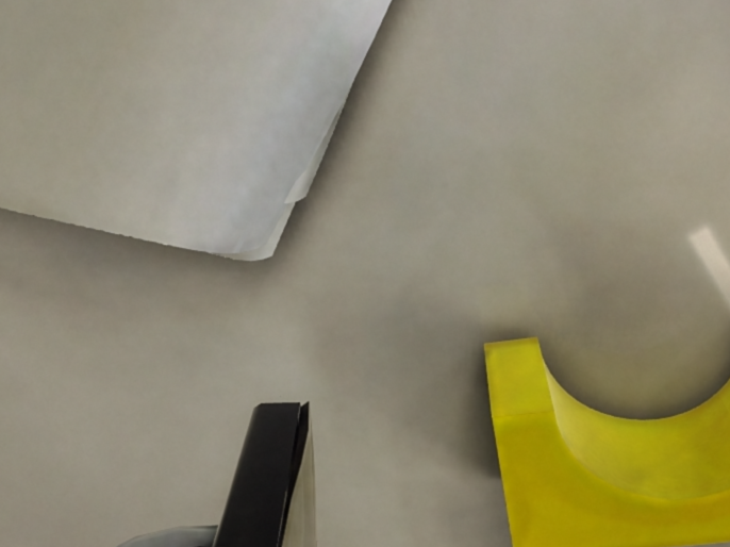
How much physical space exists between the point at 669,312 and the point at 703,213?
0.020 meters

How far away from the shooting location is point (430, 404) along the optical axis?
0.237 m

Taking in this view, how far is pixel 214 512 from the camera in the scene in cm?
24.7

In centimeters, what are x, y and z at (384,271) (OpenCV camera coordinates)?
(0.4, 0.0, 22.9)

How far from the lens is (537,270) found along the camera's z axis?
8.96 inches

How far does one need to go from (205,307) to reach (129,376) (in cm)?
2.1

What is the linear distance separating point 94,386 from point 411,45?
9.0cm

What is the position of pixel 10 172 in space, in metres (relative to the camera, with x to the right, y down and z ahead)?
(-0.058, -0.016, 0.199)

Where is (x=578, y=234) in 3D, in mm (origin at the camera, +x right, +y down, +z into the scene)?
(39, -7, 225)

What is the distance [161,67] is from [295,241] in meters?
0.046

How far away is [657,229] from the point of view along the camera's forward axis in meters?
0.224

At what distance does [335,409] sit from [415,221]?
0.041 m

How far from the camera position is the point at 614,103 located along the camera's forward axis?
0.712 feet

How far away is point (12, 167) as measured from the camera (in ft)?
0.653

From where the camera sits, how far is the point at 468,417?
9.35 inches

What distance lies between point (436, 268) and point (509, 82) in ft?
0.121

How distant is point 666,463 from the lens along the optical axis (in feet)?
0.713

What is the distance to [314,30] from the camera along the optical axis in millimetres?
199
